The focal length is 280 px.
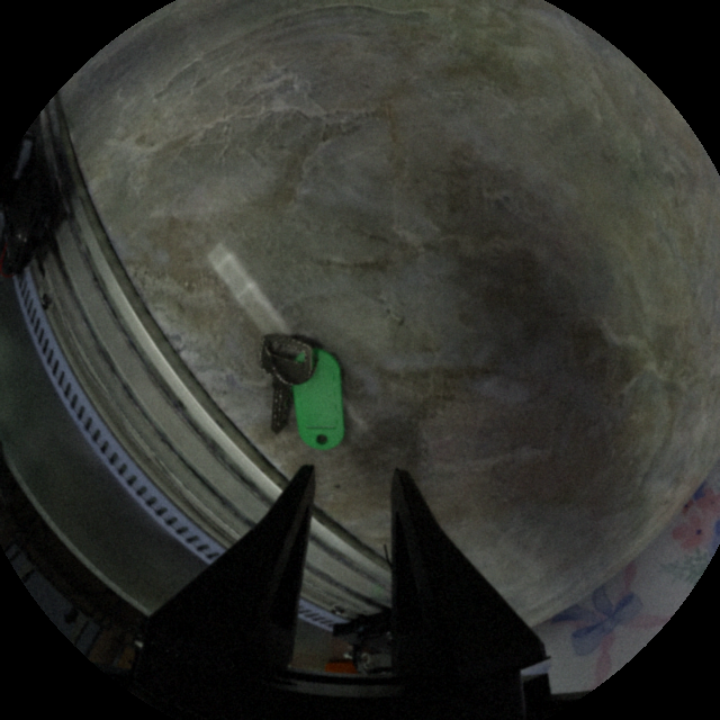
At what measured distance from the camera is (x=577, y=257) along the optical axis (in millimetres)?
105

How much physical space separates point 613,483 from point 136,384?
1.166 feet

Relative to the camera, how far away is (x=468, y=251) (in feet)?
0.351

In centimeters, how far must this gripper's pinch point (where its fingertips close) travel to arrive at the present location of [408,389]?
4.8

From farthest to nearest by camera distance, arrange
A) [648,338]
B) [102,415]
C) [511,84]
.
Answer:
1. [102,415]
2. [648,338]
3. [511,84]

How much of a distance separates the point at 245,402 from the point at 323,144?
0.125m

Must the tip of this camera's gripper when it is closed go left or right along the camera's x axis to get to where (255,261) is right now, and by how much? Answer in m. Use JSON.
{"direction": "left", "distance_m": 0.042}

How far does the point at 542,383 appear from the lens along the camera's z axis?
12.3 cm

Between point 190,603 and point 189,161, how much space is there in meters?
0.166

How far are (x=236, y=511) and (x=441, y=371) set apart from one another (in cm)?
16.1

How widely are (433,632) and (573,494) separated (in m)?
0.187

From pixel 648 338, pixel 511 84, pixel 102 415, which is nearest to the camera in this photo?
pixel 511 84

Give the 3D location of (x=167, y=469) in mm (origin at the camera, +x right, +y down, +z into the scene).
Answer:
(-127, 72, 143)

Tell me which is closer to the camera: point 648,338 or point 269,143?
point 269,143

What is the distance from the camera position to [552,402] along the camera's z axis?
0.126 m

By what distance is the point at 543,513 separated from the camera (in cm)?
15.0

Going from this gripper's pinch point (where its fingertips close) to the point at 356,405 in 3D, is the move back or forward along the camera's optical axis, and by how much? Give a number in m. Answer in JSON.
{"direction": "forward", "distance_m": 0.028}

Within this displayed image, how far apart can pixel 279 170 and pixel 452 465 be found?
166 millimetres

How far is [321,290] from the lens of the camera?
0.370ft

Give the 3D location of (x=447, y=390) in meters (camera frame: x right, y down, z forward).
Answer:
(0.040, 0.014, 0.124)

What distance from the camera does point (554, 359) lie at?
4.69 inches

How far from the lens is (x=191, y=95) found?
8.1 cm

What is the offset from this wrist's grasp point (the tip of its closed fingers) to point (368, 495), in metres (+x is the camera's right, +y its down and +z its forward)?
(0.007, 0.029, 0.043)

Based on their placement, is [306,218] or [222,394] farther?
[222,394]

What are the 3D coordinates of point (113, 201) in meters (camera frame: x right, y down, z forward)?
(-0.143, -0.092, 0.097)

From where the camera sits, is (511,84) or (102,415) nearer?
(511,84)

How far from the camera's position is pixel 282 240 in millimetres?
107
